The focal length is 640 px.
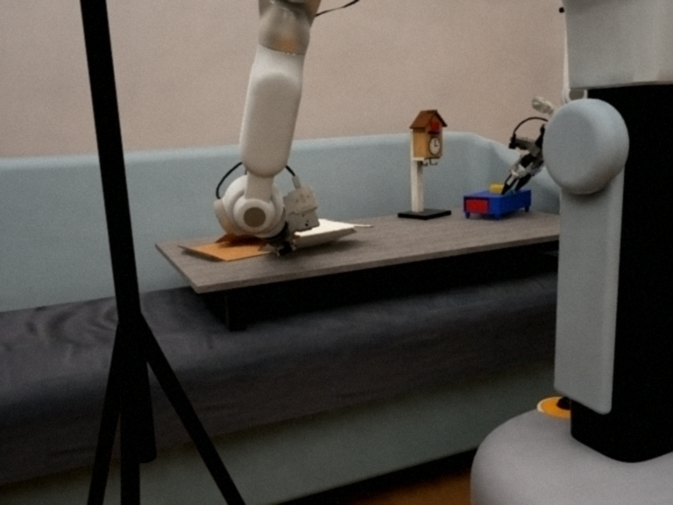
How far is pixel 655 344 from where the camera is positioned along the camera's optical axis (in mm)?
1002

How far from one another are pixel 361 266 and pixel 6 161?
0.932 m

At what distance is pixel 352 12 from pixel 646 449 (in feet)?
5.012

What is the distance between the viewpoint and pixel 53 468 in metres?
1.040

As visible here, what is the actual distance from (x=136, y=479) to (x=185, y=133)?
1308 mm

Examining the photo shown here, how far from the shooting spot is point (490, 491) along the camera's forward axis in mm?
1053

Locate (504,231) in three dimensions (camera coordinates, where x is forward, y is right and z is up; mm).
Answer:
(1482, 390, 48)

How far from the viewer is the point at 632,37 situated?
2.972 feet

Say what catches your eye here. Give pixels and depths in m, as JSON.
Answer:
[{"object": "tripod", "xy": [133, 449], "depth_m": 0.751}, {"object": "blue box", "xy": [496, 202], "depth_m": 1.618}, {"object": "clock stand", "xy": [415, 207], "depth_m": 1.763}]

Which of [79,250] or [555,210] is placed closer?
[79,250]

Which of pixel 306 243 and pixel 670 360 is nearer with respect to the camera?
pixel 670 360

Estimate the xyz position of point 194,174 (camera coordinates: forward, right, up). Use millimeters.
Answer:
(1704, -378, 210)

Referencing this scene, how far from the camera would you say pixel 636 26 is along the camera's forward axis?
898 millimetres

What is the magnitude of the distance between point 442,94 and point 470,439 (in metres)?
1.230

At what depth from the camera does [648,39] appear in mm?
894

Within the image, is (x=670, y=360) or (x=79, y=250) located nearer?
(x=670, y=360)

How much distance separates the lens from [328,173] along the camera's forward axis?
1848 mm

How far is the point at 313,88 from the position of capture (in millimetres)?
2011
